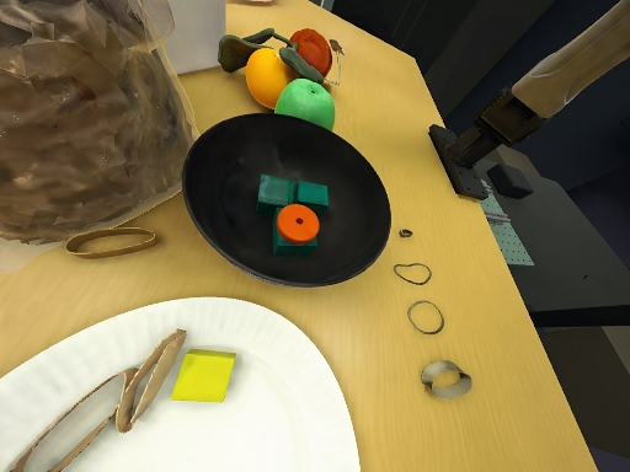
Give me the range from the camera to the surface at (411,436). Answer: Roughly 16.5 centimeters
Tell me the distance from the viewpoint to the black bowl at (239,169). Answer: Roughly 19.7 centimeters
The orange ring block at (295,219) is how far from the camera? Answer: Roughly 17.0 centimeters
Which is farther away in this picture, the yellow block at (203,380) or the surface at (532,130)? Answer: The surface at (532,130)
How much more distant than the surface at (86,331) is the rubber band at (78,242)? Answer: Roughly 3.1 centimeters
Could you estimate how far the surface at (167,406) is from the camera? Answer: Roughly 12.6 centimeters
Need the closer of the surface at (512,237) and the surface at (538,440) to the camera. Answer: The surface at (538,440)
